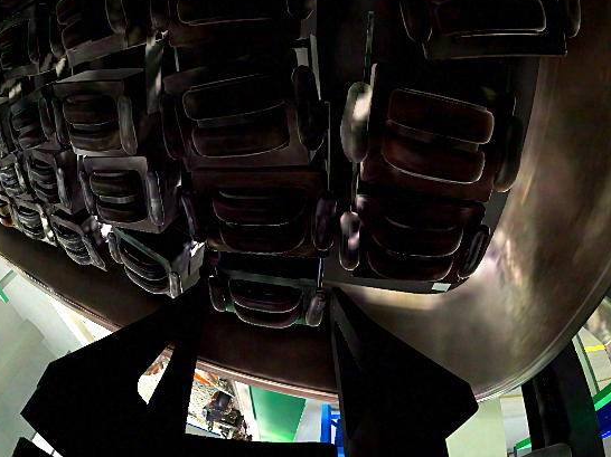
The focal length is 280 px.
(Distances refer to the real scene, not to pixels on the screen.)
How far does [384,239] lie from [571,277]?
0.239ft

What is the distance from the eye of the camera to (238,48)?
0.089m

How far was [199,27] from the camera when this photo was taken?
6.4 centimetres

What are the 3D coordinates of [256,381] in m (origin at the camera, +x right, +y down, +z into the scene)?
(-0.021, 0.069, 0.112)

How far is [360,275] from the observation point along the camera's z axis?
106mm

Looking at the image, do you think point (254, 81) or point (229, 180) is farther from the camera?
point (229, 180)

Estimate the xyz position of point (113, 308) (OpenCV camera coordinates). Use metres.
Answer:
(-0.103, 0.045, 0.124)

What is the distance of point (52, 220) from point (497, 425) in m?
2.101

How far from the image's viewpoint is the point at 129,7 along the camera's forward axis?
0.196 ft

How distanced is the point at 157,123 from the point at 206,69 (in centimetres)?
4.5

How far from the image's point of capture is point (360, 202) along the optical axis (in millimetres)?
86

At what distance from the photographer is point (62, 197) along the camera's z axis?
103 millimetres

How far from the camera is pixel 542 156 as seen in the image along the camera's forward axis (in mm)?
82

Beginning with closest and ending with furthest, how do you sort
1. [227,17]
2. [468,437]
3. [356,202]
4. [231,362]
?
[227,17], [356,202], [231,362], [468,437]

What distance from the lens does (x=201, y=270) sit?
0.150 meters

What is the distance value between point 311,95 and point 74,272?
0.176 m

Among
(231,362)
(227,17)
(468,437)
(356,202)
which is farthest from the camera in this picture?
(468,437)

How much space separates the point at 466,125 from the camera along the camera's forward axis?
0.197 feet

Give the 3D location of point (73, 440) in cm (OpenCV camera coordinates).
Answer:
(-4.6, 4.5, 3.2)

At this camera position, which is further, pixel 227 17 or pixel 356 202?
pixel 356 202

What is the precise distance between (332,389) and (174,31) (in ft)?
0.483

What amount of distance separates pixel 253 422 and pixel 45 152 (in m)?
0.512

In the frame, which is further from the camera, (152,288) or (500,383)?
(152,288)
